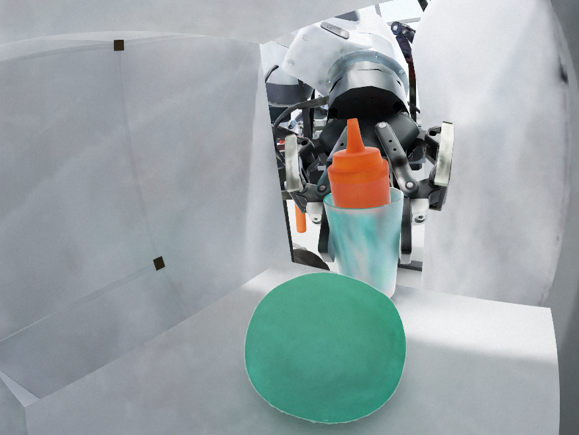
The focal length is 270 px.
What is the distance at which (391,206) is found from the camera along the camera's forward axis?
138 mm

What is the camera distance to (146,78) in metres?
0.145

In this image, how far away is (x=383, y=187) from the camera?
13.9 cm

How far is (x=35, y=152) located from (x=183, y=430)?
16.2 cm

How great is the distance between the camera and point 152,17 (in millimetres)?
119

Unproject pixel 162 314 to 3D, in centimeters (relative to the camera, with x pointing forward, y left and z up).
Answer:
(17.1, 9.0, -6.9)

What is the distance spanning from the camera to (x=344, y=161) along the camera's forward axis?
137mm

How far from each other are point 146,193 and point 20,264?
0.308 ft

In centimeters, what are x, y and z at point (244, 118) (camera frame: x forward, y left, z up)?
(21.5, 3.7, 8.3)

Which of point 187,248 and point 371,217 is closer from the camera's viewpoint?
point 371,217

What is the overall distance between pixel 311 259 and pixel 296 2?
774 millimetres

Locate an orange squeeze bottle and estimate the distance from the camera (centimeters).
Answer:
[359,187], 13.6 centimeters

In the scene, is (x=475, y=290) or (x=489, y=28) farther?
(x=475, y=290)

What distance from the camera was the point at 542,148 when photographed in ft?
0.420

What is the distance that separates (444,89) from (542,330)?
0.260m

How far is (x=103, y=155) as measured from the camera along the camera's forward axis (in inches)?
5.22

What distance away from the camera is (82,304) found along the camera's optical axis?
12.6 centimetres

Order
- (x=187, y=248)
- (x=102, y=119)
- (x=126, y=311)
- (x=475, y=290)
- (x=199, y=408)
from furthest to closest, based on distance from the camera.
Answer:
(x=475, y=290) > (x=187, y=248) > (x=126, y=311) > (x=102, y=119) > (x=199, y=408)
